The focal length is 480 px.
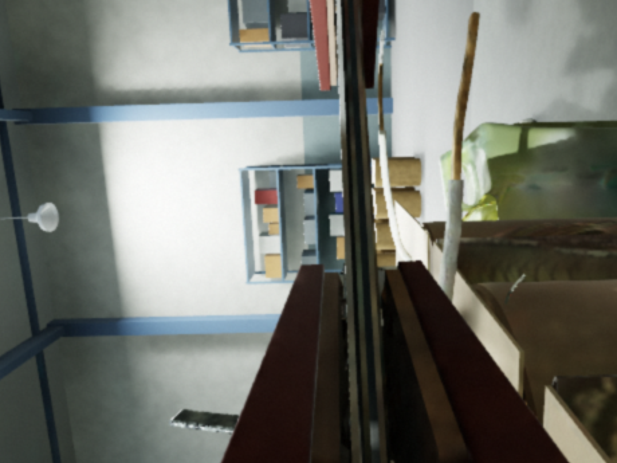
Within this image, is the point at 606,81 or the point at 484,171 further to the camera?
the point at 606,81

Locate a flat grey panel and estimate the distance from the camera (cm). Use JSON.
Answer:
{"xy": [353, 380], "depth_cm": 3.3}

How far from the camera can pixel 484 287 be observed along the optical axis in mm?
338

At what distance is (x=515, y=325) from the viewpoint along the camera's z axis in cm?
28.6

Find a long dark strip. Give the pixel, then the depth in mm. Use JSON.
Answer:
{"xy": [191, 423], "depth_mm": 442}

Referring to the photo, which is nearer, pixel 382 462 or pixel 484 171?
pixel 382 462

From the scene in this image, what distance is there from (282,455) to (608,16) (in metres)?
1.420

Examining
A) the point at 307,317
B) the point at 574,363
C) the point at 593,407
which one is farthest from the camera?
the point at 574,363

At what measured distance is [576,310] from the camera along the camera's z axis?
29.4cm

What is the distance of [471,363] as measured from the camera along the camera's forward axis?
0.042 meters

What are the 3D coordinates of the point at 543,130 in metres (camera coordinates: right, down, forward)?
(0.479, -0.204, 0.957)

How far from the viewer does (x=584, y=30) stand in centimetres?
124.8

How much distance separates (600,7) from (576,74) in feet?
0.594

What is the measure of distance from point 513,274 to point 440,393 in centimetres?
44.6

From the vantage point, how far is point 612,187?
2.971 ft

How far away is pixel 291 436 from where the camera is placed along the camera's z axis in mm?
34

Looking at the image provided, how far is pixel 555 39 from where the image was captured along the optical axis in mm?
1418

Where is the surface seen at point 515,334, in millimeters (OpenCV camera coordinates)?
(124, 62, 280)

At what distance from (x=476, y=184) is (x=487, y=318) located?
31.36 inches
